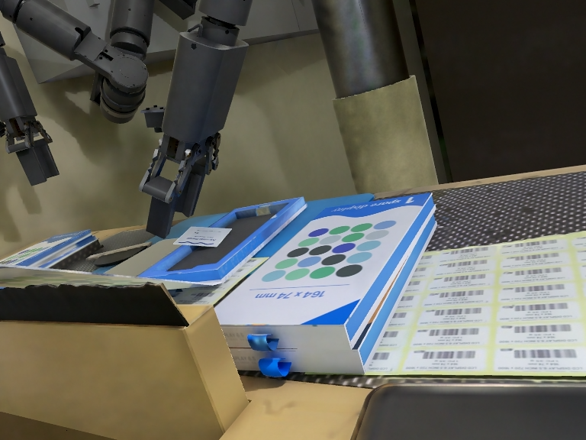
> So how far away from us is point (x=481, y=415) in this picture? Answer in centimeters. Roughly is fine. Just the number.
20
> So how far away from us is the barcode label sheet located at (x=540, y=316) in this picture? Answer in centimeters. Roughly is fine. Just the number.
26
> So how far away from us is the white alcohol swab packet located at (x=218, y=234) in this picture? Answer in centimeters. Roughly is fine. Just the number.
57
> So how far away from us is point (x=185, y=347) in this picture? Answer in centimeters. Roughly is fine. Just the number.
24
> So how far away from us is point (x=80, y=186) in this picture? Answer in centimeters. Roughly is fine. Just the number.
110
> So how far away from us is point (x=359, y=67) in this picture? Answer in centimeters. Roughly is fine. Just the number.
84
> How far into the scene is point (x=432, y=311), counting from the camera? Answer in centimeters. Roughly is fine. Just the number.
30
